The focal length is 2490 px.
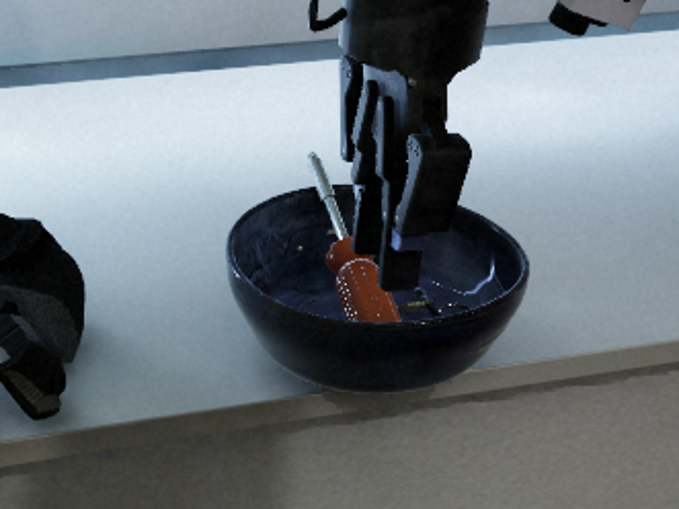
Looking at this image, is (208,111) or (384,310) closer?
(384,310)

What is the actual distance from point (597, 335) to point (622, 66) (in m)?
0.480

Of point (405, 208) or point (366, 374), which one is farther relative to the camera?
point (366, 374)

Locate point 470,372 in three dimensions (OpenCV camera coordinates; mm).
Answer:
(80, 71, 1508)

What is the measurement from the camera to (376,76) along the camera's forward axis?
1.313 metres

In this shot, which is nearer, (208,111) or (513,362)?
(513,362)

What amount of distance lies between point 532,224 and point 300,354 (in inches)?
12.50

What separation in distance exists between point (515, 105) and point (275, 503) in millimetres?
501

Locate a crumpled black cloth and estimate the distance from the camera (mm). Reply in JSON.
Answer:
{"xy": [19, 315], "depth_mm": 1448}

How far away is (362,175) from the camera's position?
1342mm

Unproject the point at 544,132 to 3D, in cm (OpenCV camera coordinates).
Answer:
(15.3, -9.1, 185.6)

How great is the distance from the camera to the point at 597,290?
162.0 centimetres

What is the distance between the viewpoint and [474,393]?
1.517 meters

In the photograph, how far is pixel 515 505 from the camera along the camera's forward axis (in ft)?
5.221

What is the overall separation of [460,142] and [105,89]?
65.8cm

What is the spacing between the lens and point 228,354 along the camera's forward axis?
1504mm

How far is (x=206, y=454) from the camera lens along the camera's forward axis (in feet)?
4.835

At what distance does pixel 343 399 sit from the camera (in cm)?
147.7
